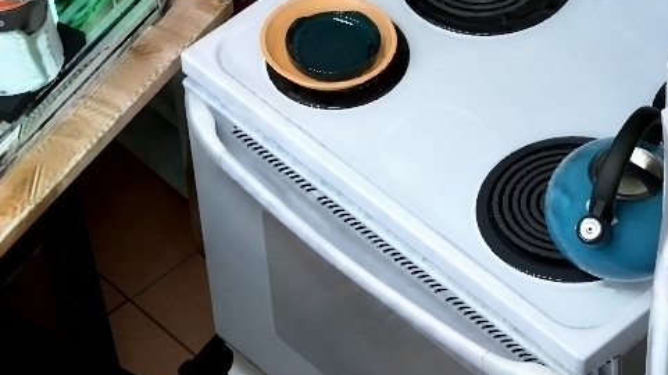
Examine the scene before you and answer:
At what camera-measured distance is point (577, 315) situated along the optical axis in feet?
12.520

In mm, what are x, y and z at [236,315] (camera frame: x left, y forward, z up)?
(141, 4500, -186)

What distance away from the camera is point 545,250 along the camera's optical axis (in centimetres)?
387.0

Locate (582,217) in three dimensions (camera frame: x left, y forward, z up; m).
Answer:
(-0.299, 3.738, -0.036)

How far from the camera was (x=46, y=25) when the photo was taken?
4.073m

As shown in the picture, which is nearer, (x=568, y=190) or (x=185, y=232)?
(x=568, y=190)

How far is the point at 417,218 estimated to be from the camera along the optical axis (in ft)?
12.898

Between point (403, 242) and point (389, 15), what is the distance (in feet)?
1.208

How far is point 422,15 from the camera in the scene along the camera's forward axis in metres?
4.179

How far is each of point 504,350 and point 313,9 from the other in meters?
0.570

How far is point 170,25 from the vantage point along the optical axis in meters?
4.249

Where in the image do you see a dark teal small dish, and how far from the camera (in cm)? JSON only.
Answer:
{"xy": [315, 35], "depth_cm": 413.7}

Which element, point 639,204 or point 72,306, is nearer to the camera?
point 639,204

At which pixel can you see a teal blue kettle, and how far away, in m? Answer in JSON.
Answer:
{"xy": [578, 215], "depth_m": 3.783}

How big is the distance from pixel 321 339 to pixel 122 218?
0.945 meters

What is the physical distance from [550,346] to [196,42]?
70.0cm

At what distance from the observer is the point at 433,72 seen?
4.112m

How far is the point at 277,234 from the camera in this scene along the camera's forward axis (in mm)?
4237

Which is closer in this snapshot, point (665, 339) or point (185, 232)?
point (665, 339)
